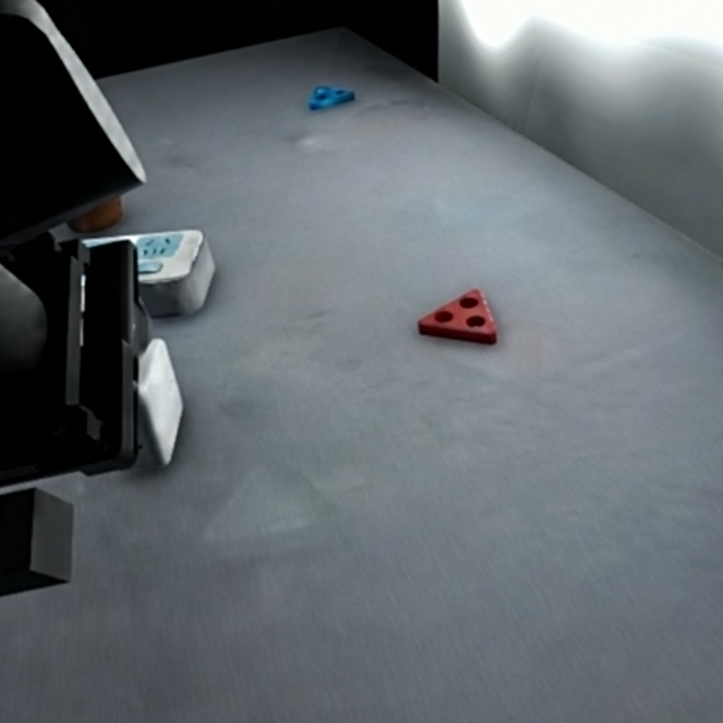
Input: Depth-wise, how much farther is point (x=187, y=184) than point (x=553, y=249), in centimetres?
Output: 17.0
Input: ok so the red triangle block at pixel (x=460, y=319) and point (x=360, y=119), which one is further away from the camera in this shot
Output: point (x=360, y=119)
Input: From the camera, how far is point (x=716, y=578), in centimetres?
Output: 39.6
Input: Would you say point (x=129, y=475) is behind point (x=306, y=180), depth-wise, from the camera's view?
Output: No
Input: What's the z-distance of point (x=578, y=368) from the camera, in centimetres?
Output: 52.1
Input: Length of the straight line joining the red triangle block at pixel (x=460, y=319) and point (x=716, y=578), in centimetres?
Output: 22.8
